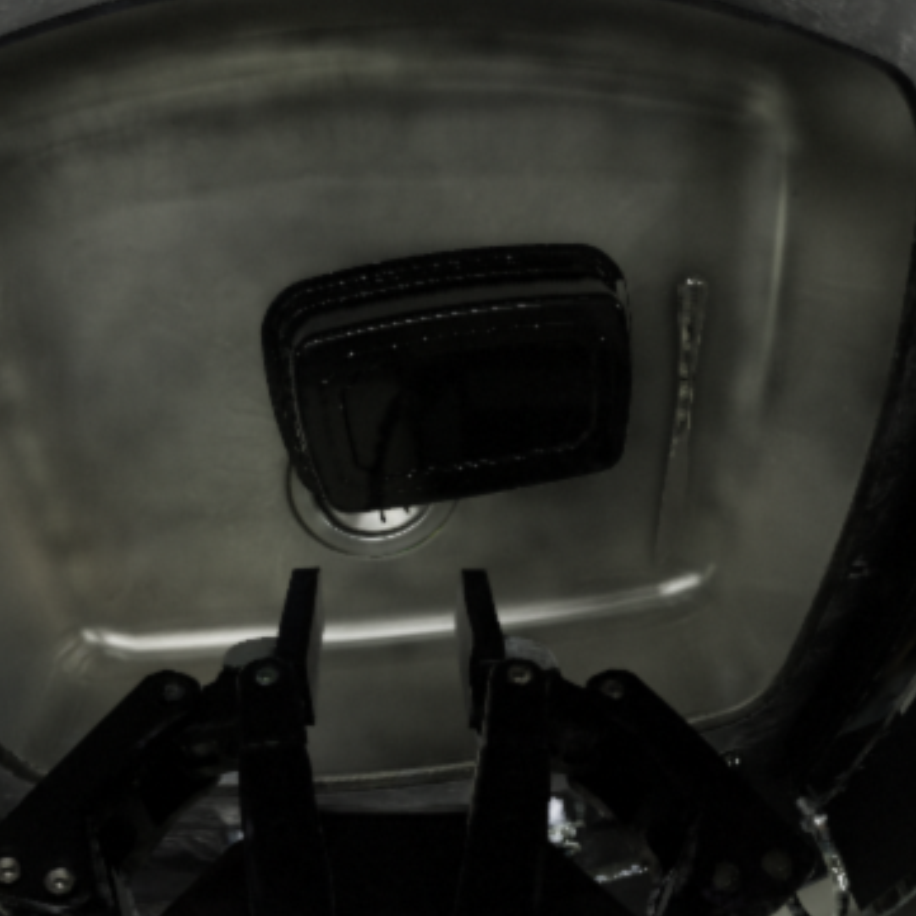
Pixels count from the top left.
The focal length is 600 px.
Work out how far the butter knife is from the camera's viewpoint. Report lengths in centimeters.
32.9
What does the black rectangular container at (493, 374) measure across? Report lengths in centimeters.
14.1
